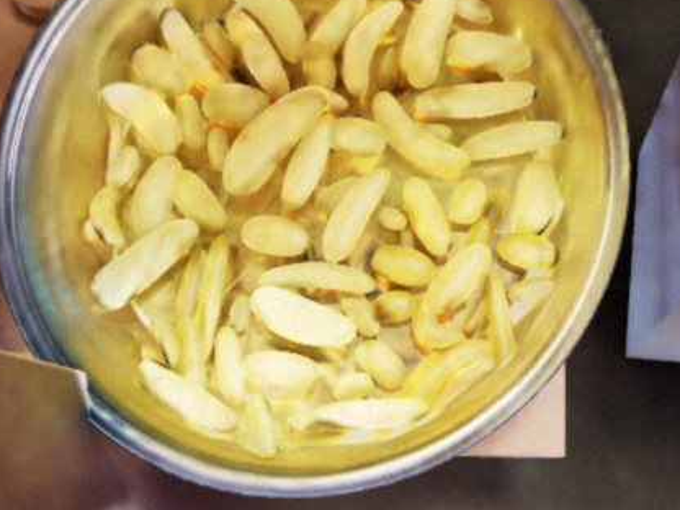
Q1. Could you estimate how far the potato wedge at 538,177 is from the camera? Answer in inches. Leave out the unit.
A1. 17.9

Q2. Find out if point 507,263 is farther than 32 inches from the camera
A2. No.

Q3. Checking: how far is point 152,371 from my camera right now? Answer in inches. Leave out the unit.
A3. 17.5

Q4. Checking: how far is point 203,281 from my camera right now? Answer in inches. Leave out the unit.
A4. 18.1

Q5. Check: point 474,175 nearer than 30 inches to camera?
A5. Yes.

